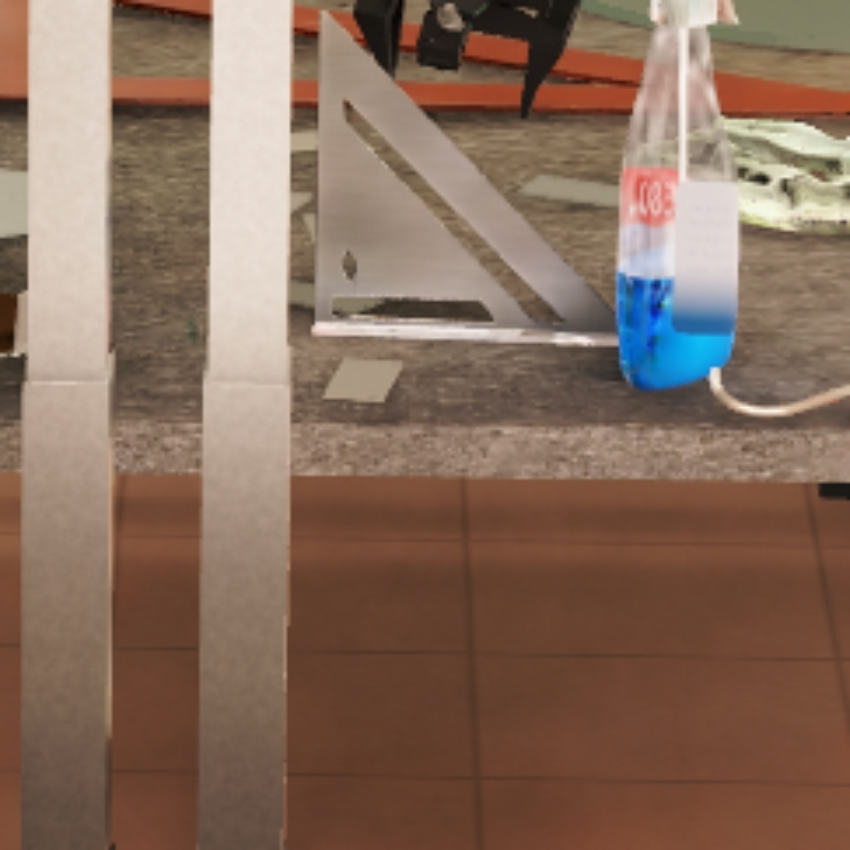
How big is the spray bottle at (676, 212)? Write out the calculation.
True span ≈ 20.9 cm
Opposite edges: (676, 27), (676, 388)
Apparent span = 388 − 27 = 361 px
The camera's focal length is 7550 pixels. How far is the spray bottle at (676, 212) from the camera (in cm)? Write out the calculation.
Distance = focal length × true span ÷ apparent span = 7550 × 20.9 ÷ 361 = 437.1 cm
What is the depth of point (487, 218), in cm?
440.7
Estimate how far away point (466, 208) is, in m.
4.407
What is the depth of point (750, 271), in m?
4.556
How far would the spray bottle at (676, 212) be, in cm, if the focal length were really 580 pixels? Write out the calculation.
Distance = focal length × true span ÷ apparent span = 580 × 20.9 ÷ 361 = 33.6 cm
